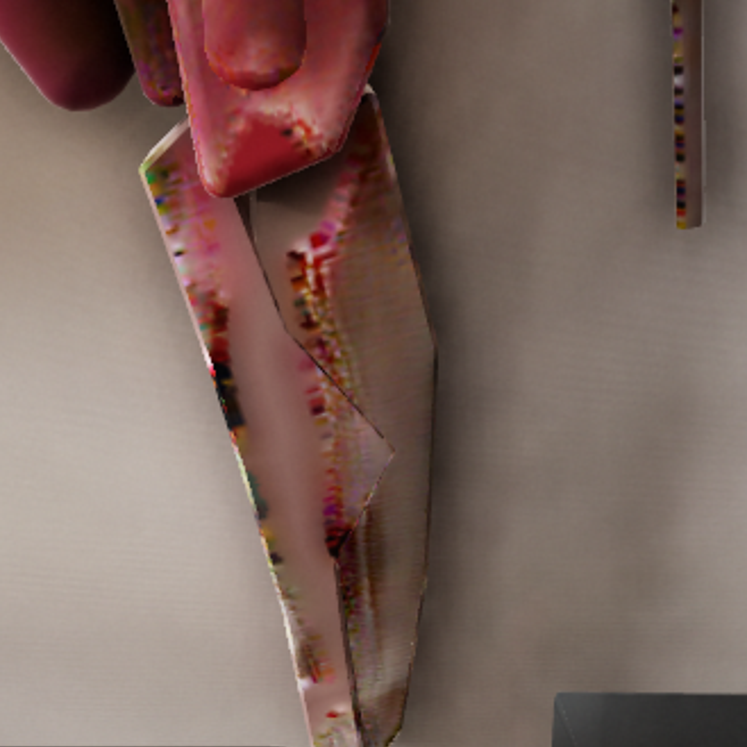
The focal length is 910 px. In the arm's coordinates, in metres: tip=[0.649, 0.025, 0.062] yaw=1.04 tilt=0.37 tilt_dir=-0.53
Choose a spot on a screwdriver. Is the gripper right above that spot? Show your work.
Screwdriver: at (693, 160)
Spot straight below the gripper: (245, 575)
Offset right in the image ≈ 0.057 m
Offset up in the image ≈ 0.067 m
Image right, in the arm's axes = (cos(yaw), sin(yaw)) = (cos(1.04), sin(1.04)) = (0.506, 0.862)
Image up, in the arm's axes = (-sin(yaw), cos(yaw)) = (-0.862, 0.506)
Move = offset right × image right + offset up × image up = 0.057 × (0.506, 0.862) + 0.067 × (-0.862, 0.506) = (-0.029, 0.083) m
Target = tip + move = (0.649, 0.025) + (-0.029, 0.083) = (0.620, 0.108) m
Length of the move = √((-0.029)² + 0.083²) = 0.088 m
Lined up (within 0.02 m)? 0.088 ≥ 0.02, so no
